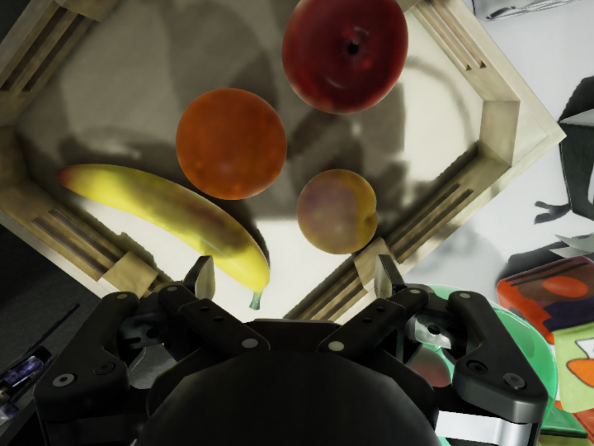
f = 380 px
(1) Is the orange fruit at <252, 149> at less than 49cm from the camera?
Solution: Yes
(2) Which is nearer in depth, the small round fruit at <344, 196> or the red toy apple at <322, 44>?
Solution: red toy apple
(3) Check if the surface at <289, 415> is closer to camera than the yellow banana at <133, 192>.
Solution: Yes
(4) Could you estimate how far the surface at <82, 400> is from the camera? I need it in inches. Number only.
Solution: 4.1
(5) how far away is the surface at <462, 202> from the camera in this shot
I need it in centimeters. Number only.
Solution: 26.3
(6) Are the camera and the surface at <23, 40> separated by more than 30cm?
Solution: No
